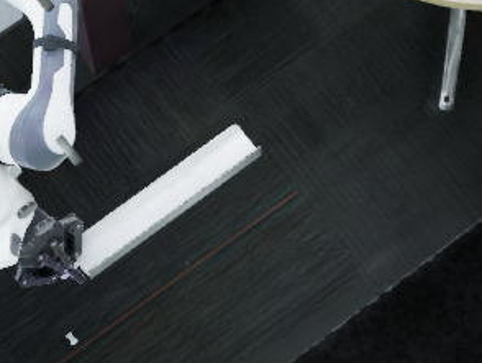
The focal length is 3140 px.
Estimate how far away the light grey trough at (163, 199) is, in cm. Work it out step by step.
Actual span ≈ 30.5 cm
Endpoints: (78, 262), (248, 138)
Apparent span = √((248 − 78)² + (262 − 138)²) = 210 px
Depth = focal length × actual span / apparent span = 3140 × 30.5 / 210 = 456.0 cm
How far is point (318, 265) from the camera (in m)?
5.589
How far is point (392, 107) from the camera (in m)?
5.677
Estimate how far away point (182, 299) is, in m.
5.576
